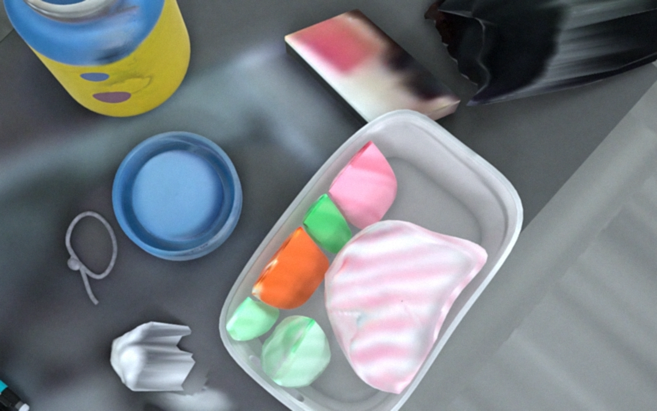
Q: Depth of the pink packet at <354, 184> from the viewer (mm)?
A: 676
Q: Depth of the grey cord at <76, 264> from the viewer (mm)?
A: 736
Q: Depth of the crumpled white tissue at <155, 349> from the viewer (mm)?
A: 717
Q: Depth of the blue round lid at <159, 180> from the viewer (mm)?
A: 728
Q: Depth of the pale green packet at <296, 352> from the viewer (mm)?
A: 643
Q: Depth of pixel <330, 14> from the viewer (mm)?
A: 778
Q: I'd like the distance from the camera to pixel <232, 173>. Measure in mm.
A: 723
